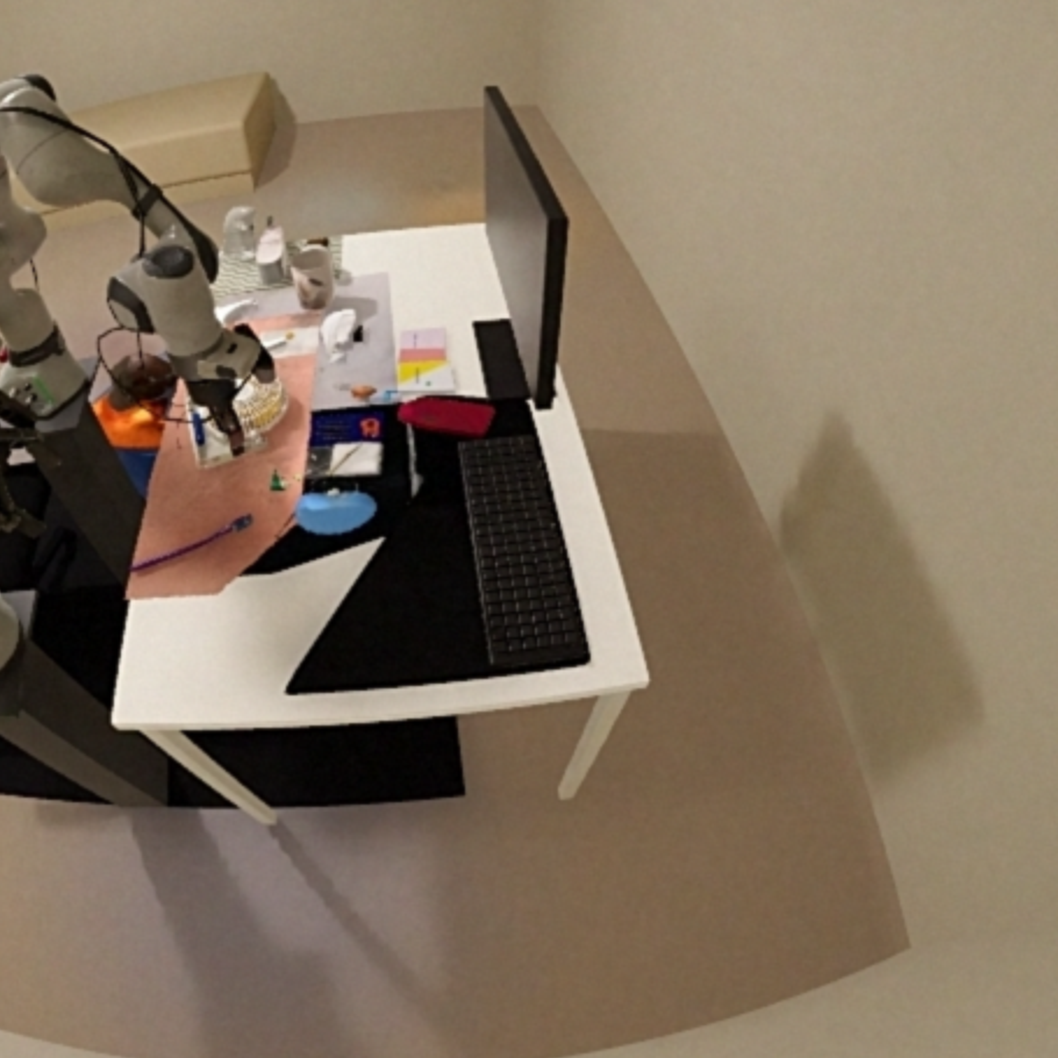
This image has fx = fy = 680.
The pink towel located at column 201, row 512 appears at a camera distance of one hundred eight centimetres.
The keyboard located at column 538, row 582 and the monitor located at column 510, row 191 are sixty centimetres apart.
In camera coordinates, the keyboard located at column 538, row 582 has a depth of ninety-six centimetres.
